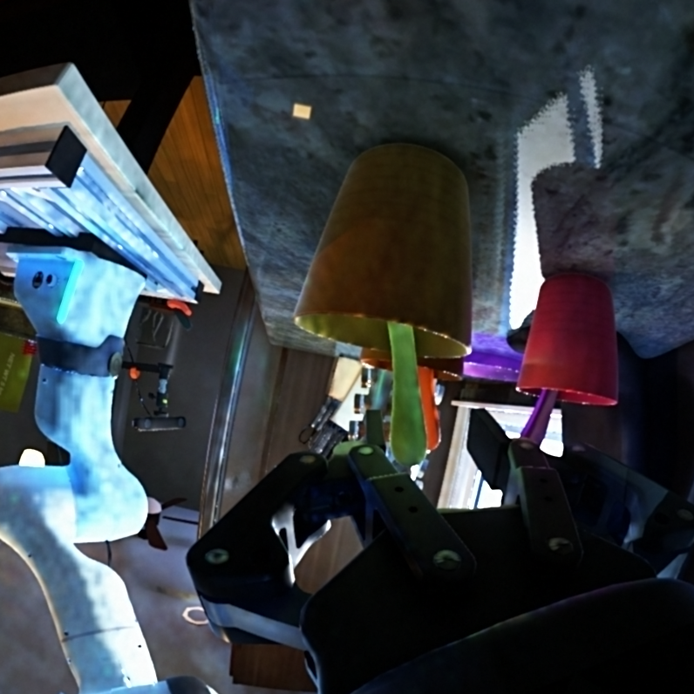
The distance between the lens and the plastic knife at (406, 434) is 206 millimetres.
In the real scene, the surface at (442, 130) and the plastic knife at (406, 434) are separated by 156 millimetres, point to point.
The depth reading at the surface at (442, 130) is 137 millimetres.
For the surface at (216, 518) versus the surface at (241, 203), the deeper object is the surface at (216, 518).
